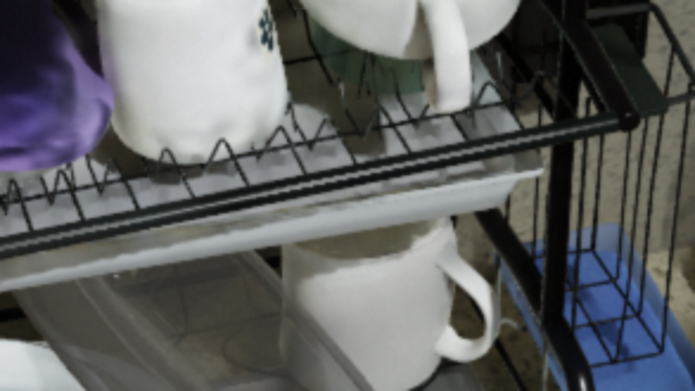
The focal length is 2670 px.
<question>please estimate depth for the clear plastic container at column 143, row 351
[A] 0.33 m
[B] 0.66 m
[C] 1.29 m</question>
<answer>C</answer>
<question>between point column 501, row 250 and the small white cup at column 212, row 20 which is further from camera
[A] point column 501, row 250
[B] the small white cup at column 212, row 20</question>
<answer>A</answer>
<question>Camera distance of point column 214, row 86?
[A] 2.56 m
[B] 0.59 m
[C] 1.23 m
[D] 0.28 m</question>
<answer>C</answer>
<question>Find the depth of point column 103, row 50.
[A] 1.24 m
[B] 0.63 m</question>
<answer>A</answer>
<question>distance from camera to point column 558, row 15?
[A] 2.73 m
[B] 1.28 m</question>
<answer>B</answer>
